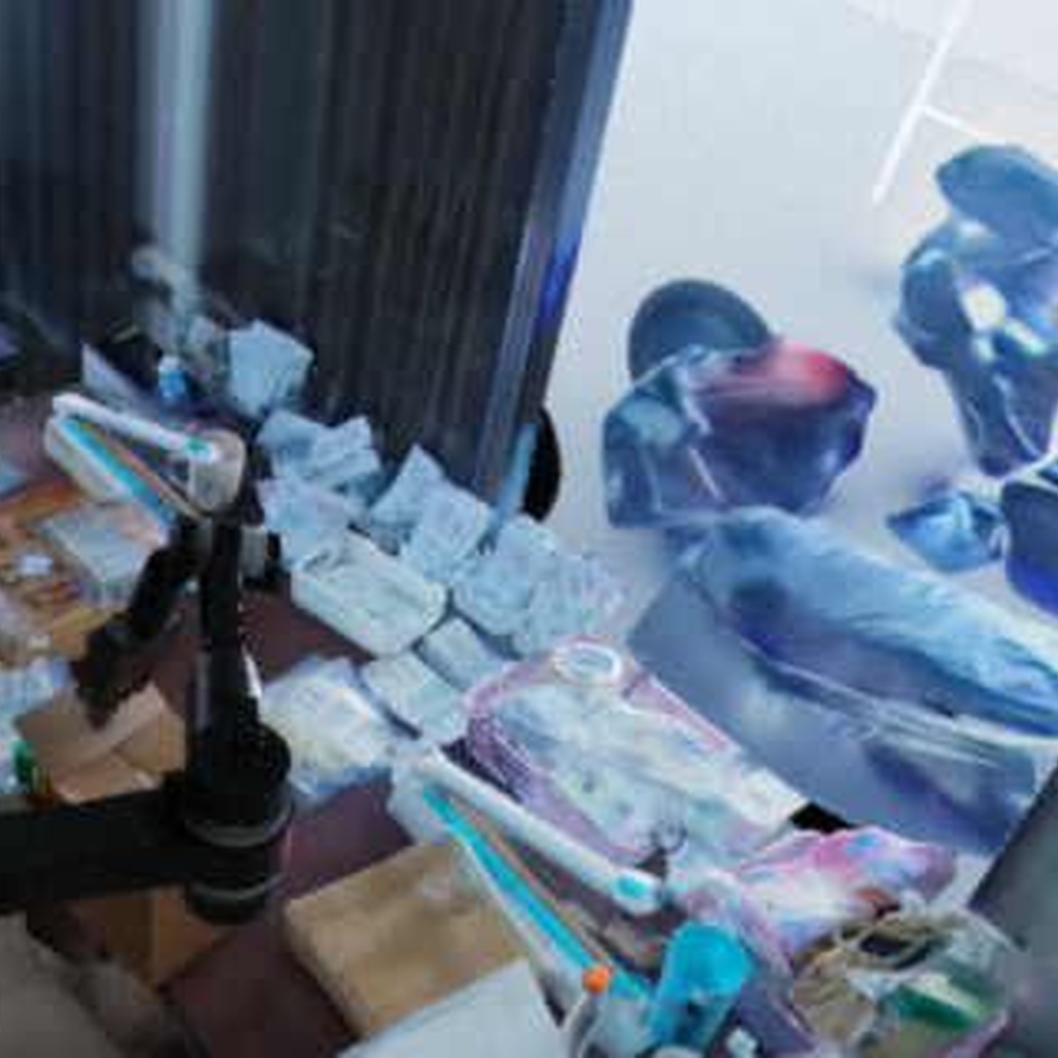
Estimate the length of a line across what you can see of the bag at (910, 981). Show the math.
True size ≈ 23.4 cm
Edges: (797, 981), (1024, 981)
Size in pixels = 1024 - 797 = 227 px
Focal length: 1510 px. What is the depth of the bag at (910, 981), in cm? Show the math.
Distance from the camera = focal length · true size / size in pixels = 1510 · 23.4 / 227 = 155.7 cm
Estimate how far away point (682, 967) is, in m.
1.68
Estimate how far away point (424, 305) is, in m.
2.30
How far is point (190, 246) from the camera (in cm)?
279.8
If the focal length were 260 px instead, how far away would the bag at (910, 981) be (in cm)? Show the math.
Distance from the camera = focal length · true size / size in pixels = 260 · 23.4 / 227 = 26.8 cm
